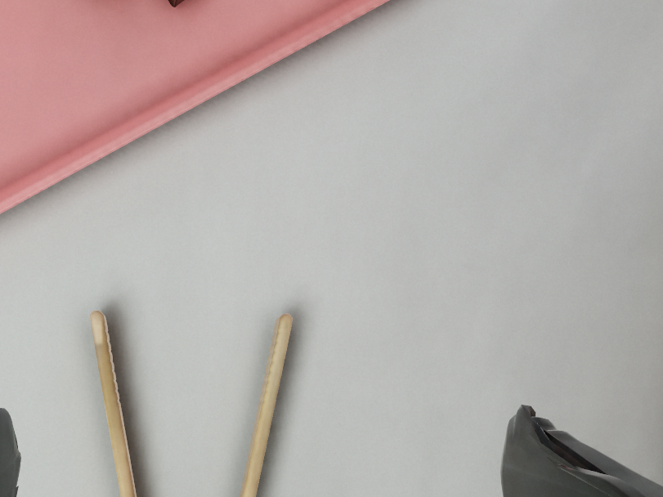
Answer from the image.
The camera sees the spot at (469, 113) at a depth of 331 millimetres.
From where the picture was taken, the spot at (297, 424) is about 302 millimetres away.
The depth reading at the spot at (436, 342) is 315 millimetres.
